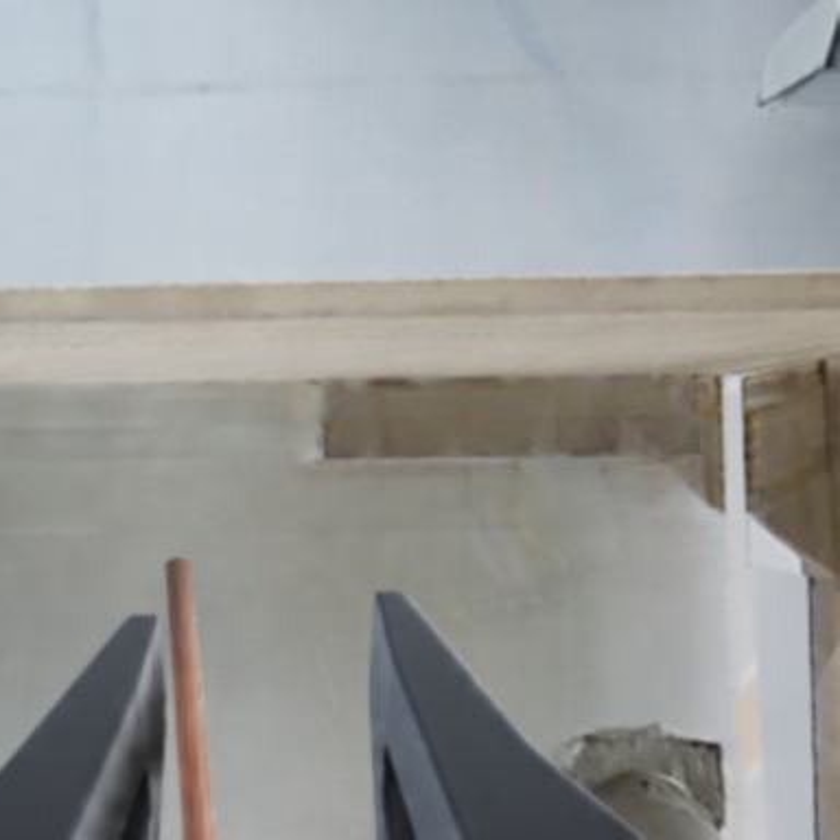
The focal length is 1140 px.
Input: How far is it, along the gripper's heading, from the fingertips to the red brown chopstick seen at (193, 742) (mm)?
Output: 52
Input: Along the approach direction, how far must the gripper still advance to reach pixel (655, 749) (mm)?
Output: 157
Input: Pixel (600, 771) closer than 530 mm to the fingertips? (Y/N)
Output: Y
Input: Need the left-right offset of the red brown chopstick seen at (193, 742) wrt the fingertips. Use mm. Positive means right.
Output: -14
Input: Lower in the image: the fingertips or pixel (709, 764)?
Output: pixel (709, 764)
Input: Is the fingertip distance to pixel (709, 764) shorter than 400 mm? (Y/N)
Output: Y
